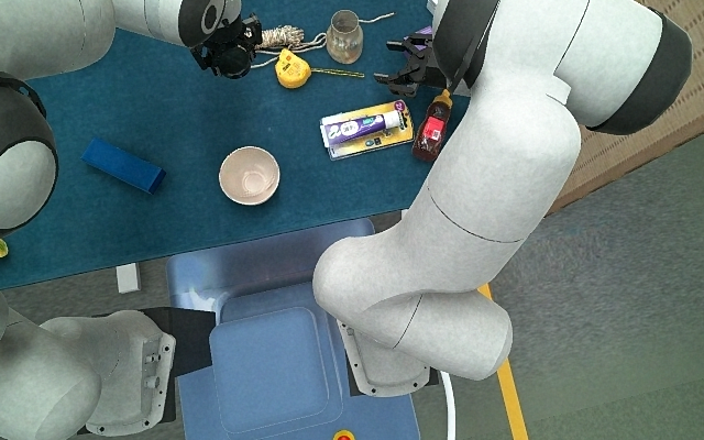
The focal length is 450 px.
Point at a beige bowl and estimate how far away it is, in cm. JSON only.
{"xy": [241, 175], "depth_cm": 94.6}
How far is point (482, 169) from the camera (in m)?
0.357
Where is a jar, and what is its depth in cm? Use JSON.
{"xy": [340, 33], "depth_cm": 93.9}
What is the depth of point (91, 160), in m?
0.922
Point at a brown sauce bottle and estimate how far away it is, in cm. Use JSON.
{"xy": [436, 130], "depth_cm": 94.3}
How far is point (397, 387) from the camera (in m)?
0.848
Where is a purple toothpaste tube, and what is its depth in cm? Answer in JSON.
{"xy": [345, 133], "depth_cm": 94.6}
